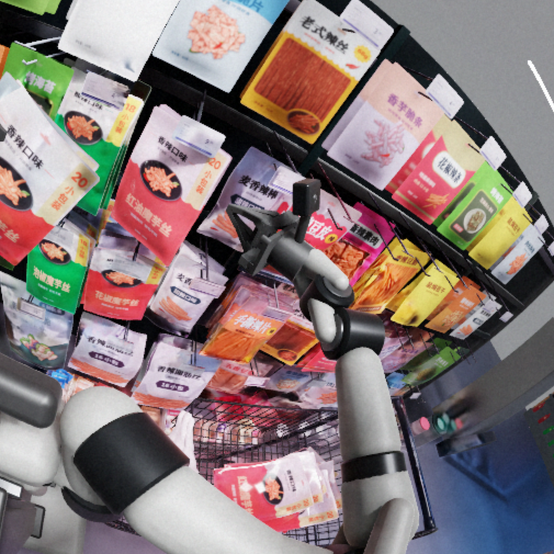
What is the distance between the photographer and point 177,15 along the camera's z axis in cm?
40.1

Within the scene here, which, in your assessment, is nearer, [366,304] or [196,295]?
[196,295]

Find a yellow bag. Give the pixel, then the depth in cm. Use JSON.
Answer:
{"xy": [489, 255], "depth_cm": 88.2}

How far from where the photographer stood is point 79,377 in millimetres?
1114

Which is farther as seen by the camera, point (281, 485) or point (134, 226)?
point (281, 485)

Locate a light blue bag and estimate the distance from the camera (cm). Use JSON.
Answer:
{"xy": [250, 4], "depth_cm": 40.3}

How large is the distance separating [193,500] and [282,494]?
721 mm

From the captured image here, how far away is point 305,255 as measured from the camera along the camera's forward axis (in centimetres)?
41.9

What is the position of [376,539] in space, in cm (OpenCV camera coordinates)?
(8.2, 21.6, 19.4)

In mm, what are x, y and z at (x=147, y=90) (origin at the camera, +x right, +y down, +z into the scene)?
(-222, -313, 449)

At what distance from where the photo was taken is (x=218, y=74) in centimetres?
48.8

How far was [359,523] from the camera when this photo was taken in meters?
0.222

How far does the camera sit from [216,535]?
0.185 m

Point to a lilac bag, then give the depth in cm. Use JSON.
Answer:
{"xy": [362, 142], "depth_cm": 57.5}

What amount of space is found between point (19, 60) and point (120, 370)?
990 mm

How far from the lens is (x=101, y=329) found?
2.994ft

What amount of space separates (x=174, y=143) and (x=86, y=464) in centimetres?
49.2

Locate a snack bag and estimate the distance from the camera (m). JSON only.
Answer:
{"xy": [311, 72], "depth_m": 0.476}

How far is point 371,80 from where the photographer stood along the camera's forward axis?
53.6 centimetres

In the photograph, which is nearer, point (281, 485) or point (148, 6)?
point (148, 6)

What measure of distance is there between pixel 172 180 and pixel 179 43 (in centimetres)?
25.2
